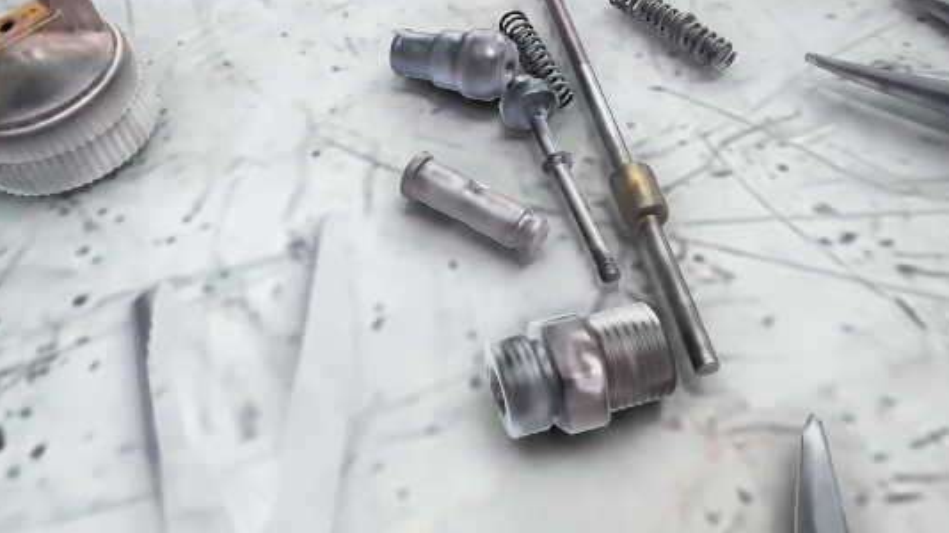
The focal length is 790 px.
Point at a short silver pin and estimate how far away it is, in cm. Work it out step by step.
Position in the image: (452, 194)
Edge pixels: (405, 169), (545, 239)
Size in the image = sqrt((545 - 405)**2 + (239 - 169)**2) = 157 px
Actual size ~ 2.6 cm
Depth = focal length * actual size / size in the image = 790 * 2.6 / 157 = 13.1 cm
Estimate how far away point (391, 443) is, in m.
0.110
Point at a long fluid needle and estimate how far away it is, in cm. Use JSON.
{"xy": [637, 196], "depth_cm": 12.3}
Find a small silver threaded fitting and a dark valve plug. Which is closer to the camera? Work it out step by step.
Small silver threaded fitting: pixel (594, 382), depth ~ 9.8 cm
Dark valve plug: pixel (486, 70), depth ~ 14.2 cm
Depths: 9.8 < 14.2
Answer: small silver threaded fitting
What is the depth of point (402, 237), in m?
0.133
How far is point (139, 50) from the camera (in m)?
0.176
